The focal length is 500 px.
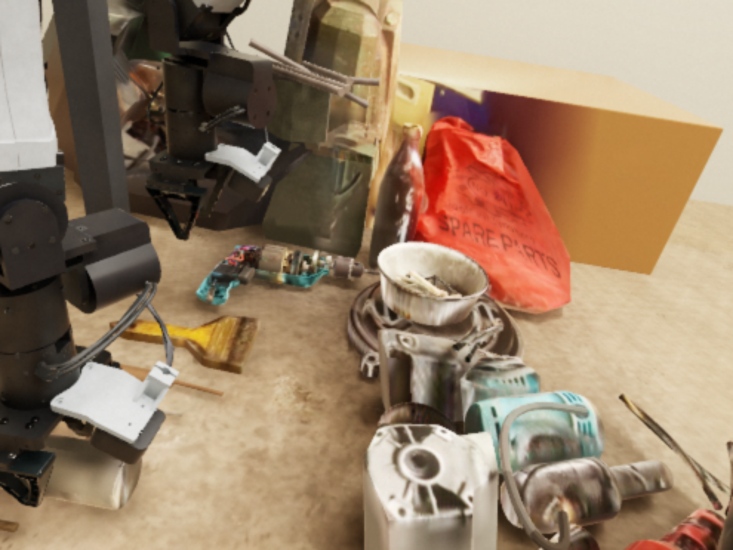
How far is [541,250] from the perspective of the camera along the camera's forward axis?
863mm

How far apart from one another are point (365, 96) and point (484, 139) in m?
0.26

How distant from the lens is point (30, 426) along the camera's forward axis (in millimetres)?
365

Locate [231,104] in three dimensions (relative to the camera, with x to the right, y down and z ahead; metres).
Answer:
(-0.142, -0.181, 0.527)

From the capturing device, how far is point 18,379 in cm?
36.2

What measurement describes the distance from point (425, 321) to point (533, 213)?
353mm

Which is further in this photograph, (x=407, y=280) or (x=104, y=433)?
(x=407, y=280)

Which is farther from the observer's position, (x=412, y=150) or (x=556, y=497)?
(x=412, y=150)

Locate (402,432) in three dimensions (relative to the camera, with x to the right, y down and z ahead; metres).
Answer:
(0.032, 0.140, 0.442)

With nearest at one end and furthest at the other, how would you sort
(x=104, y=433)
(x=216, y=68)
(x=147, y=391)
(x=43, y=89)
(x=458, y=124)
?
(x=43, y=89) < (x=104, y=433) < (x=147, y=391) < (x=216, y=68) < (x=458, y=124)

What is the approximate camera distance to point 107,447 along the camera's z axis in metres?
0.39

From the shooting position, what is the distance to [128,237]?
39.7 cm

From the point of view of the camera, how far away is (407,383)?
550 mm

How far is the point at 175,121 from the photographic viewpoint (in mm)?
567

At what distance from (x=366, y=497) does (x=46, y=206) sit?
1.067 ft

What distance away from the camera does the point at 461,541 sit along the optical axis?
39.0cm

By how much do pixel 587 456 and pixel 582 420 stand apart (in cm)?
3.6
